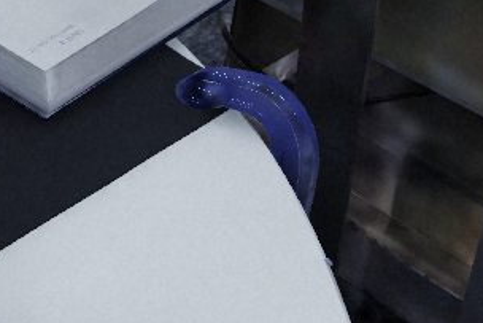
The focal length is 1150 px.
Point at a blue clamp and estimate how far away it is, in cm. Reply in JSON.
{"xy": [259, 93], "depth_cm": 68.0}
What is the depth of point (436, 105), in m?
1.39
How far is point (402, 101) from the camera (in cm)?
139.9
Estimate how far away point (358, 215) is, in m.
1.39
